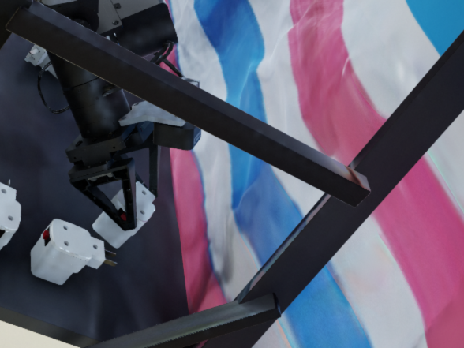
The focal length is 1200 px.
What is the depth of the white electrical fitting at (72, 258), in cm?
118.0
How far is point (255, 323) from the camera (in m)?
1.116
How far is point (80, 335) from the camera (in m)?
1.167
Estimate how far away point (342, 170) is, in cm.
101.4
